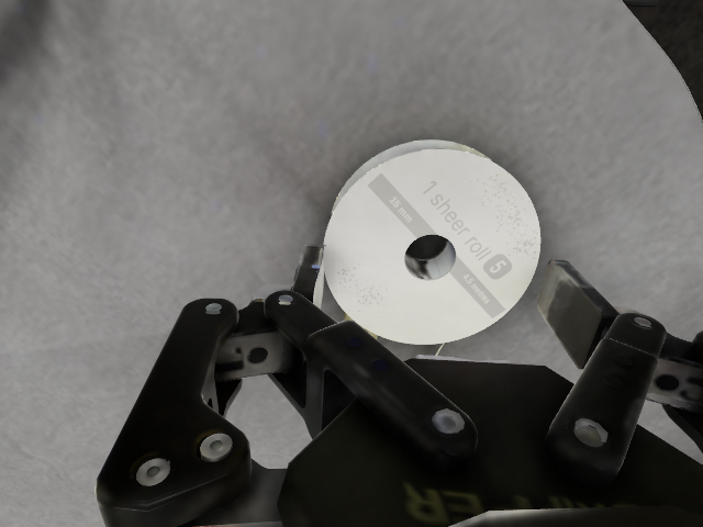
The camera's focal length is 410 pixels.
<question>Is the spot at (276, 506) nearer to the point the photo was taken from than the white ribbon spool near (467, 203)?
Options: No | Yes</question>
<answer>Yes</answer>
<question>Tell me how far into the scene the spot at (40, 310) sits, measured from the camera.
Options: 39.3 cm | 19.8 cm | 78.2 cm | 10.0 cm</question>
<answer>19.8 cm</answer>
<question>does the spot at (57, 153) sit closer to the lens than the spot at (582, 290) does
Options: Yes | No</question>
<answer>No</answer>
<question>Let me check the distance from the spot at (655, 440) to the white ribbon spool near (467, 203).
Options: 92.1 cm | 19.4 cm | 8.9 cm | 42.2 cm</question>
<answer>8.9 cm</answer>
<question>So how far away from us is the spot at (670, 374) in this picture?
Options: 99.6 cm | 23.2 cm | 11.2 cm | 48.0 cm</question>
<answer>11.2 cm</answer>
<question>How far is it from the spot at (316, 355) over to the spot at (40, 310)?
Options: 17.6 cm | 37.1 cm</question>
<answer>17.6 cm</answer>
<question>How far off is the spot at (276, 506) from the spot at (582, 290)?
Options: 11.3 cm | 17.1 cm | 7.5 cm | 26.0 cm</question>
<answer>11.3 cm</answer>
